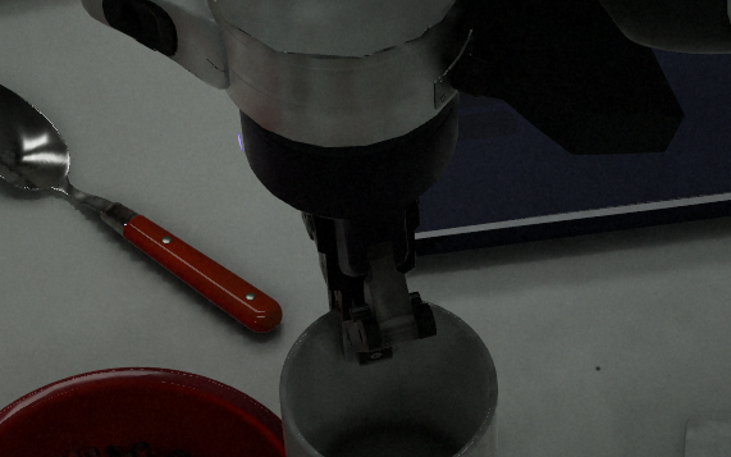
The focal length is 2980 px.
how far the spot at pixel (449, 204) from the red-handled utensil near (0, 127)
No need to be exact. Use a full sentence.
Taking depth into account, the spot at pixel (449, 204) and the red-handled utensil near (0, 127) are 0.2 meters apart.
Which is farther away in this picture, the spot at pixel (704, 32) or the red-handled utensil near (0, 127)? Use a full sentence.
Between the spot at pixel (704, 32) and the red-handled utensil near (0, 127), the greater distance from the camera belongs to the red-handled utensil near (0, 127).
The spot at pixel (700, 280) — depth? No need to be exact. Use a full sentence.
The image puts the spot at pixel (700, 280) at a depth of 1.3 meters.
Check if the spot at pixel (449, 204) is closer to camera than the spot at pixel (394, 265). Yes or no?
no
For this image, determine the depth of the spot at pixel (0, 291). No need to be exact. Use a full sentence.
The depth at the spot at pixel (0, 291) is 1.3 meters.
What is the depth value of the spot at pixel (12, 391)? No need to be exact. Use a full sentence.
In camera coordinates, the spot at pixel (12, 391) has a depth of 1.3 meters.
